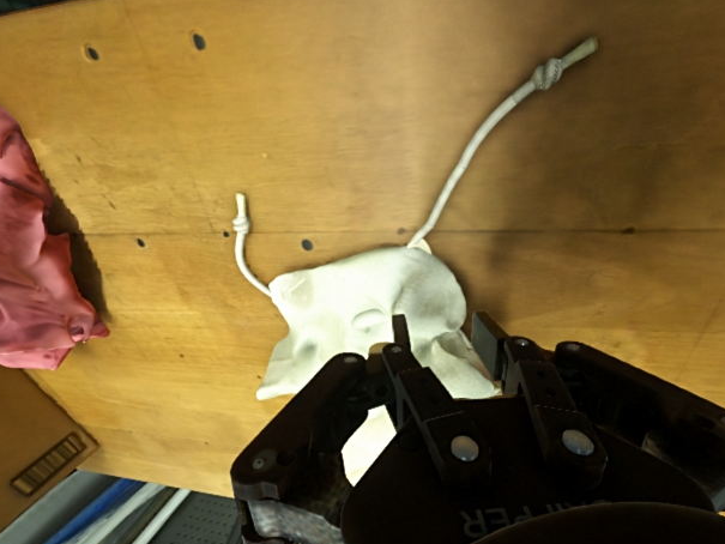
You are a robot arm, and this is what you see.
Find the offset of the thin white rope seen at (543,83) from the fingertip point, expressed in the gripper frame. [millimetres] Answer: Right: 53 mm; up: 127 mm; forward: 23 mm
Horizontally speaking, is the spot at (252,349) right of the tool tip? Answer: No
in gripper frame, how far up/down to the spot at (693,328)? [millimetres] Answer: Down: 15 mm
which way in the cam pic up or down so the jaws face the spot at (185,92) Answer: Up
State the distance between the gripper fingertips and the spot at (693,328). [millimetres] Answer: 188 mm
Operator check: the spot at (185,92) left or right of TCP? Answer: Left
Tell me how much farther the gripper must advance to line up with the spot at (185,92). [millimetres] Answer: 80 mm
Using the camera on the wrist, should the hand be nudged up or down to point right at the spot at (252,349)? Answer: Down
